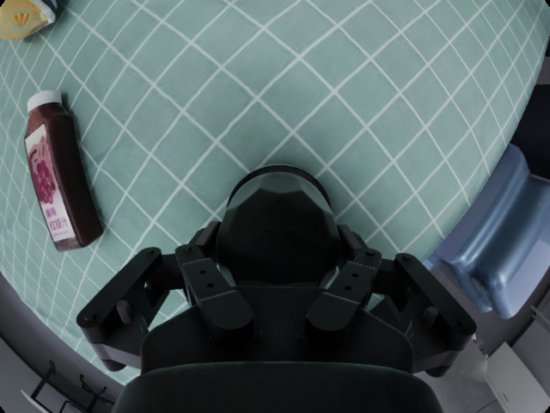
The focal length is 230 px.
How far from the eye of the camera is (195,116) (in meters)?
0.17

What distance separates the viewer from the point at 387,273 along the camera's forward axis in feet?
0.33

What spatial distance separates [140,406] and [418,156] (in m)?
0.23

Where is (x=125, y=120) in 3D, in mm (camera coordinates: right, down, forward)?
(-133, -76, 169)

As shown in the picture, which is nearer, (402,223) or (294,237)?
(294,237)

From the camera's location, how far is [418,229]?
199 mm

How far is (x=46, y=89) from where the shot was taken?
0.15m

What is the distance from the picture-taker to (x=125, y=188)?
0.19 meters

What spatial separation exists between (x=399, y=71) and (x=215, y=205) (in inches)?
7.80

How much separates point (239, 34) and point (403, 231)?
0.23 m

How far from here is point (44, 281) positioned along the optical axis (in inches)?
9.02

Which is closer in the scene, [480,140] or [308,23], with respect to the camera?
[308,23]

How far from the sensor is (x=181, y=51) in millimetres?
153

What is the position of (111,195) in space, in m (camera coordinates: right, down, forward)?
(-0.160, -0.011, 0.190)

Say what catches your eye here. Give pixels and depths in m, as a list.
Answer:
- dark reddish-brown juice bottle (68, 189): 0.152 m

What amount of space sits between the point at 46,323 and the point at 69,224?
35.2 centimetres

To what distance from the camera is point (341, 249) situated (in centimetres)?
13.1
